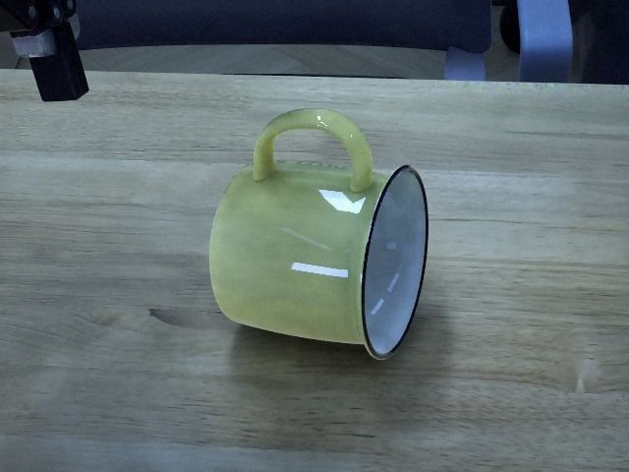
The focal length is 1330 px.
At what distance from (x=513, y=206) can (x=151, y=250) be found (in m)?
0.21

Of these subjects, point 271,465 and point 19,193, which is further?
point 19,193

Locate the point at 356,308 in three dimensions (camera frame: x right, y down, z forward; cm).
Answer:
(1.9, 3.4, 61.8)

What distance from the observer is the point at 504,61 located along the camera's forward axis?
96.33 inches

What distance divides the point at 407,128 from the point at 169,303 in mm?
230

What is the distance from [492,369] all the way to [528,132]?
240 mm

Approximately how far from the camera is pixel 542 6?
1.13 meters

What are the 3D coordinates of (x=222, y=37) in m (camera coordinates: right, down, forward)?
(-0.100, -0.214, 1.436)

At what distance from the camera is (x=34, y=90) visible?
91.7 centimetres

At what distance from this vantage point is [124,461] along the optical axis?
2.006 feet

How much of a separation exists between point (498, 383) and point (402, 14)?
31.45 inches

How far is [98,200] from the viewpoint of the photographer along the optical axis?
0.80 meters

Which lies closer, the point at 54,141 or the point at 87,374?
the point at 87,374

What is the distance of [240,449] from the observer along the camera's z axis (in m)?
0.62

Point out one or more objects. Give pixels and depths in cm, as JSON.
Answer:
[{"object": "yellow cup", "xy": [357, 263], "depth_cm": 61.3}]

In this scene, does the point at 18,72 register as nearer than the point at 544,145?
No

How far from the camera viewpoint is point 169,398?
64.7 centimetres

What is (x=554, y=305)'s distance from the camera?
0.70 metres
